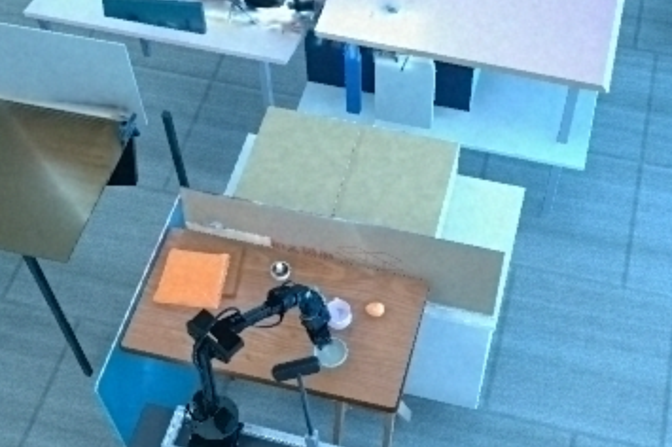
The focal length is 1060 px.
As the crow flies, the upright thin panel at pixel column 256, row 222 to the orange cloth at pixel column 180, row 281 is 0.2 m.
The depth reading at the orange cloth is 2.5 m.
